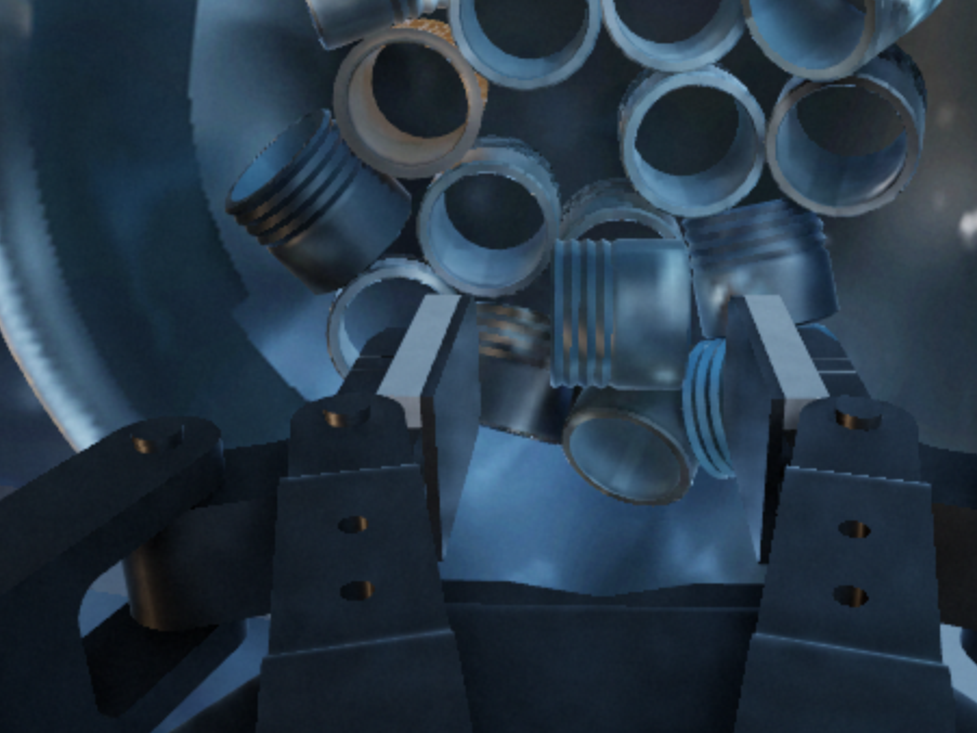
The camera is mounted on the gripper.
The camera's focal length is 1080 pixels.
Relative to the jaws, the side-to-side position of the metal sleeve at x=642, y=291 is 7 mm to the right.
The fingertips would draw level with the metal sleeve at x=642, y=291 after a forward move of 40 mm.
The end effector points straight at the spot at pixel x=585, y=473 after shifting 3 mm to the left and 49 mm down.
The forward offset of the spot at pixel x=585, y=473 from the gripper's fingertips along the gripper's axis is 58 mm.
